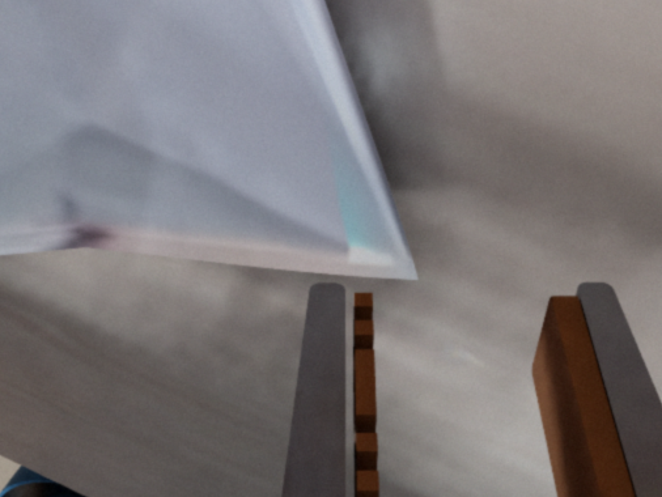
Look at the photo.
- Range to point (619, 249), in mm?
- 223 millimetres
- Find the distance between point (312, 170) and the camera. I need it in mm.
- 212 millimetres
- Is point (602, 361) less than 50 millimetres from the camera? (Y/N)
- N
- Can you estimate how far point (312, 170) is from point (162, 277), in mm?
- 89 millimetres
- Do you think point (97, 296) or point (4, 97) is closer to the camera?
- point (4, 97)
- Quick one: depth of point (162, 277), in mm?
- 277 millimetres
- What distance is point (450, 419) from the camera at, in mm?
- 276 millimetres
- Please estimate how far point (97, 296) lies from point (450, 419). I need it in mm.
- 131 millimetres
